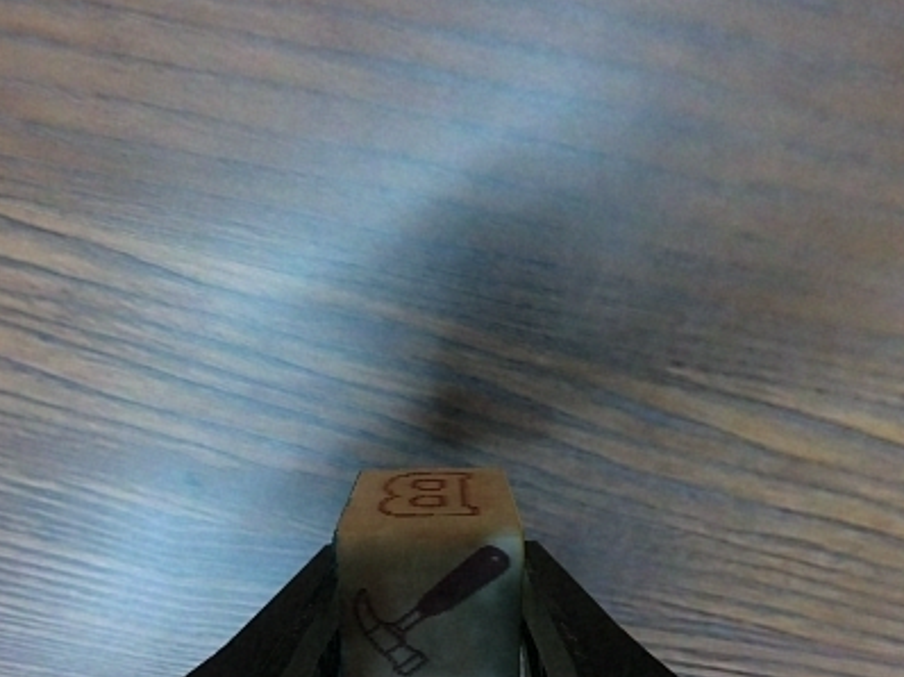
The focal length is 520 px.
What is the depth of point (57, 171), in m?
0.120
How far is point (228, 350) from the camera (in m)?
0.133
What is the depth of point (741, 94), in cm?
12.2
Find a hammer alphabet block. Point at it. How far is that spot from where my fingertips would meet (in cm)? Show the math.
Where the fingertips would meet: pixel (431, 567), depth ≈ 10.0 cm
Hammer alphabet block: pixel (394, 550), depth ≈ 8.1 cm
Forward = object depth − fingertip depth = 8.1 − 10.0 = -1.9 cm
Right of the fingertips ≈ -0.5 cm
Down from the fingertips ≈ -0.8 cm
Total distance = √(forward² + right² + down²) = √((-1.9)² + (-0.5)² + (-0.8)²) = 2.1 cm
